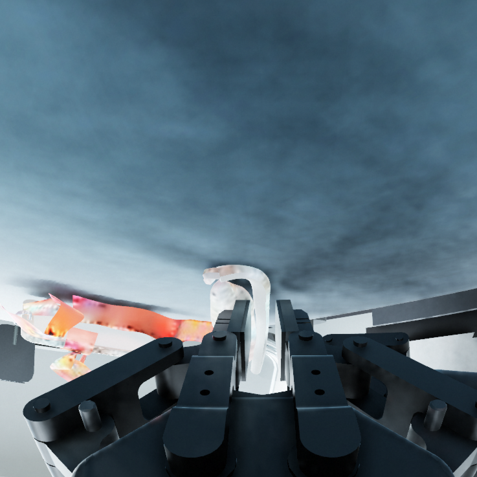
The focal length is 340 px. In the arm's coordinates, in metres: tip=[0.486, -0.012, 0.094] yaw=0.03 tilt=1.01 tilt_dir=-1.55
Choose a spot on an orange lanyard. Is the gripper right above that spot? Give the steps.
Orange lanyard: at (127, 323)
Going straight down, the gripper lands at: (262, 301)
Offset right in the image ≈ -0.095 m
Offset up in the image ≈ -0.070 m
Image right, in the arm's axes = (cos(yaw), sin(yaw)) = (cos(0.03), sin(0.03)) = (1.000, 0.030)
Image up, in the arm's axes = (-sin(yaw), cos(yaw)) = (-0.030, 1.000)
Move = offset right × image right + offset up × image up = -0.095 × (1.000, 0.030) + (-0.070) × (-0.030, 1.000) = (-0.093, -0.073) m
New position = tip + move = (0.486, -0.012) + (-0.093, -0.073) = (0.393, -0.085) m
Length of the move = √((-0.093)² + (-0.073)²) = 0.118 m
Lined up (within 0.02 m)? 0.118 ≥ 0.02, so no
